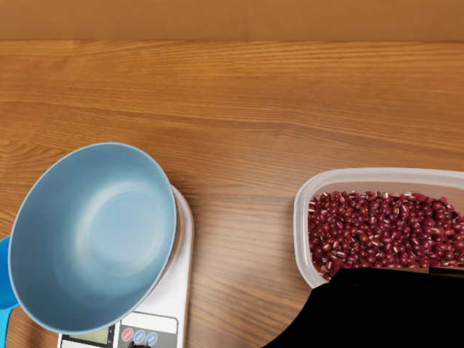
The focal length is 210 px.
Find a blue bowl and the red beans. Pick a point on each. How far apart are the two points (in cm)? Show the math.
Blue bowl: at (72, 280), depth: about 22.5 cm
Red beans: at (423, 201), depth: about 19.6 cm
Difference across the image: about 35.8 cm
Depth difference = 22.5 - 19.6 = 2.9 cm
Total distance = sqrt(difference across the image^2 + depth difference^2) = sqrt(35.8^2 + 2.9^2) = 35.9 cm
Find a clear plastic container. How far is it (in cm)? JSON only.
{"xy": [462, 189], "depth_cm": 17.5}
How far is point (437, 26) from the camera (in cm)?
27.5
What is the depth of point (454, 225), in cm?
18.6
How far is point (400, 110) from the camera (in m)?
0.269
